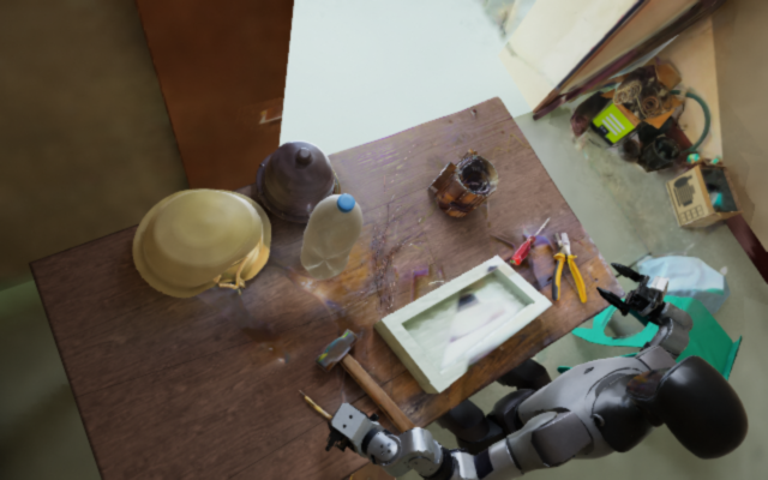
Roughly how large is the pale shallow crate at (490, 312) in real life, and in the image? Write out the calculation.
Physical size ≈ 36.3 cm
Opposite edges: (402, 362), (517, 272)
Apparent size = √((517 - 402)² + (362 - 272)²) = 146 px
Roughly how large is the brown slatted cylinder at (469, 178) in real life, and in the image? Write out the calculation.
Physical size ≈ 17.4 cm
Opposite edges: (439, 206), (489, 160)
Apparent size = √((489 - 439)² + (206 - 160)²) = 68 px
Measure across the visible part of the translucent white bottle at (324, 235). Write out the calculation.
Physical size ≈ 9.7 cm
Opposite edges: (306, 227), (352, 247)
Apparent size = √((352 - 306)² + (247 - 227)²) = 50 px
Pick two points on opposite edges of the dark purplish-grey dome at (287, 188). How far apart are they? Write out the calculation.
Physical size ≈ 18.4 cm
Opposite edges: (266, 207), (326, 156)
Apparent size = √((326 - 266)² + (207 - 156)²) = 79 px
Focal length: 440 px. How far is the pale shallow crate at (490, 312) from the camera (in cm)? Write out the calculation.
Depth = focal length × physical size / apparent size = 440 × 36.3 / 146 = 109.4 cm
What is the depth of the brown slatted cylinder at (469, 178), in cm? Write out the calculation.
Depth = focal length × physical size / apparent size = 440 × 17.4 / 68 = 112.6 cm
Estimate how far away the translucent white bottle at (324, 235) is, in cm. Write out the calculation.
Depth = focal length × physical size / apparent size = 440 × 9.7 / 50 = 85.4 cm
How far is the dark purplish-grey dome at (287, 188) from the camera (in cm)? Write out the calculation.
Depth = focal length × physical size / apparent size = 440 × 18.4 / 79 = 102.5 cm
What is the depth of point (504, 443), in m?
0.807
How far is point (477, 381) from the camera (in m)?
1.059
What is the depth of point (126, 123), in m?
1.071
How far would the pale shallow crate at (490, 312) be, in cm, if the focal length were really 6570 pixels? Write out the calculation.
Depth = focal length × physical size / apparent size = 6570 × 36.3 / 146 = 1633.5 cm
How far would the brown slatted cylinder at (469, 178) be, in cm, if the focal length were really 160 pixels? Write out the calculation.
Depth = focal length × physical size / apparent size = 160 × 17.4 / 68 = 40.9 cm
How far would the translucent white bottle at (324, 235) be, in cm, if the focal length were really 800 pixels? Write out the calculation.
Depth = focal length × physical size / apparent size = 800 × 9.7 / 50 = 155.2 cm
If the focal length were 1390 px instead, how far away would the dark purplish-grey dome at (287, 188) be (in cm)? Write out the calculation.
Depth = focal length × physical size / apparent size = 1390 × 18.4 / 79 = 323.7 cm
